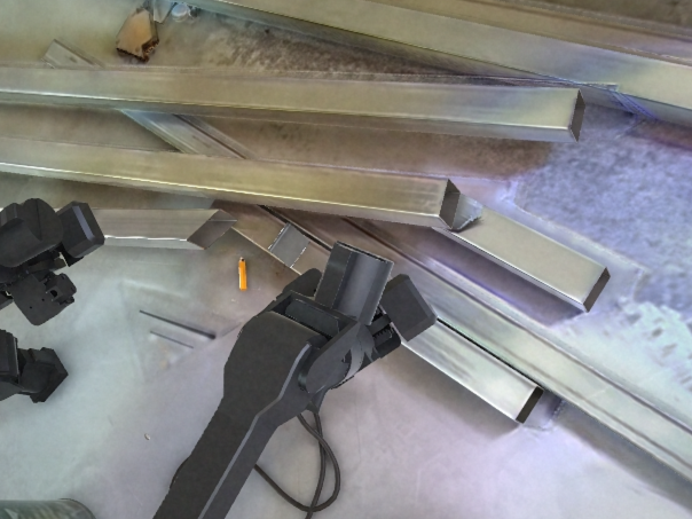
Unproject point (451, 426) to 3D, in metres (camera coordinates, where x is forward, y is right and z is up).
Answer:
(0.881, 0.127, -0.201)

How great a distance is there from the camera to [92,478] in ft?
3.558

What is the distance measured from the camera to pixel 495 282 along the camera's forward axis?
2.979 feet

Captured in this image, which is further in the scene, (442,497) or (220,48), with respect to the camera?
(220,48)

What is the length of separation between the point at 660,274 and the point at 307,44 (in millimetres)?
629

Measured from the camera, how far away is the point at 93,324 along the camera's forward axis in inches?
45.97

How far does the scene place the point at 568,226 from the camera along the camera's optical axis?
0.889 metres

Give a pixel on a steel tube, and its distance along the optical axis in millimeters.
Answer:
[223, 95], 1078 millimeters

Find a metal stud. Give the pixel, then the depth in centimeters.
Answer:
(355, 197), 90.6 centimeters

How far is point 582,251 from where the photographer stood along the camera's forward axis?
0.873m

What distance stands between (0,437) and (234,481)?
0.775m

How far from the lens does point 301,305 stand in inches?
24.90

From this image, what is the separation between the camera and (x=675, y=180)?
851 millimetres

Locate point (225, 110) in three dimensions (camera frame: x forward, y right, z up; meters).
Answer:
(1.092, -0.180, 0.222)

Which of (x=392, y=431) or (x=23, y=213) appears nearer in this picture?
(x=23, y=213)

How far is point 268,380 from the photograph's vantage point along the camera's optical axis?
1.888ft

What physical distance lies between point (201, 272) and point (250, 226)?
13.0 centimetres

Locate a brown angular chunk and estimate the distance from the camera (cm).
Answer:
(133, 30), 130.3 cm

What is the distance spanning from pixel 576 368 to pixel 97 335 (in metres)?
0.732

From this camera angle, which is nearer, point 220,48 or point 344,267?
point 344,267
